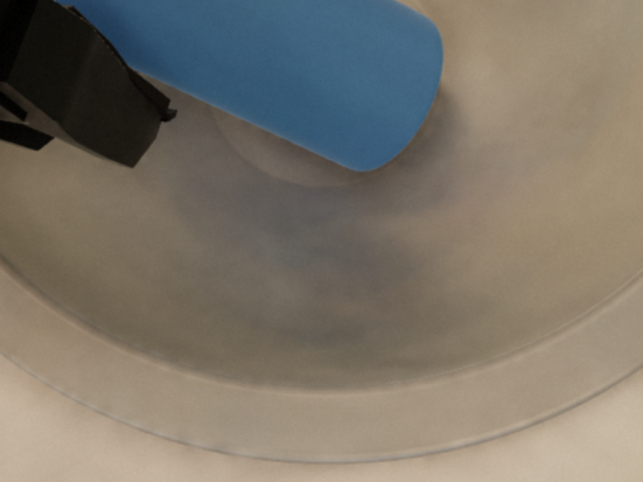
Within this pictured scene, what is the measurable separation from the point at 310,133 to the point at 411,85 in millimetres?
20

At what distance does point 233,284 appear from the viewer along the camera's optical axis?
218 millimetres

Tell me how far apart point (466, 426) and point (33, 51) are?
0.253ft

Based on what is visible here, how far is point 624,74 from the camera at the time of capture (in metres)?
0.218

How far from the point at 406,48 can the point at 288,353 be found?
58 mm

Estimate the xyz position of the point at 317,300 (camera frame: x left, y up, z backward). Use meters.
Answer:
(0.001, -0.011, -0.217)

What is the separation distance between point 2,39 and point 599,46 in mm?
121

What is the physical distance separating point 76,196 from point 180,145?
0.028 m

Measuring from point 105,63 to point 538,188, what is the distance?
0.091m

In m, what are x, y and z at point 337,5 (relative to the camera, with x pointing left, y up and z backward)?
(-0.003, 0.040, -0.204)

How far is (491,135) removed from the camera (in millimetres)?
234

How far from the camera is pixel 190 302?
20.9 cm

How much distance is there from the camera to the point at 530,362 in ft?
0.555

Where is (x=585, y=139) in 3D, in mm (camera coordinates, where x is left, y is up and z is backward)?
(-49, 19, -220)

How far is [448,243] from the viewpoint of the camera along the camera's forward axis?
0.224 meters

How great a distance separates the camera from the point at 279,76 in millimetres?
202

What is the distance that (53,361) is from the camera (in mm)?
171

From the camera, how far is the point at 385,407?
0.552 ft
